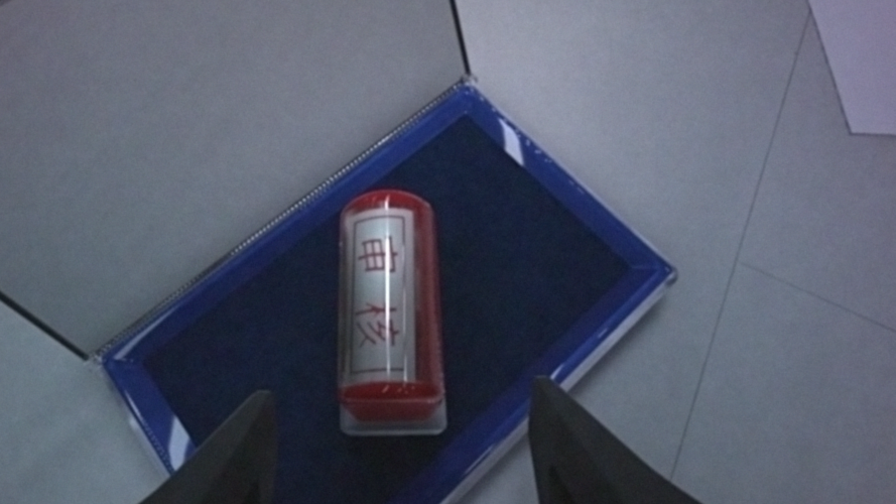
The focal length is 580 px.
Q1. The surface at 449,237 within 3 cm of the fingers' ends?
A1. No

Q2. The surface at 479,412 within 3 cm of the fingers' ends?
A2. No

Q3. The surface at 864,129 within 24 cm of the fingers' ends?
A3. Yes

